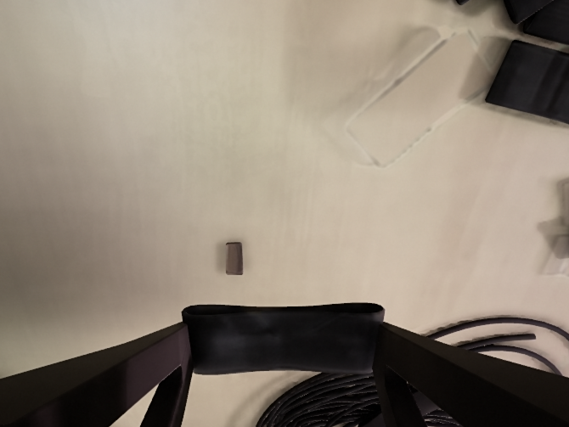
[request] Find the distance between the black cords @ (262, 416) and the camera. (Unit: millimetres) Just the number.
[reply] 250
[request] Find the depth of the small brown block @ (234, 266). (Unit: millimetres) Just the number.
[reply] 197
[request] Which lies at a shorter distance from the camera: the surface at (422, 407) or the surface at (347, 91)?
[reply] surface at (347, 91)
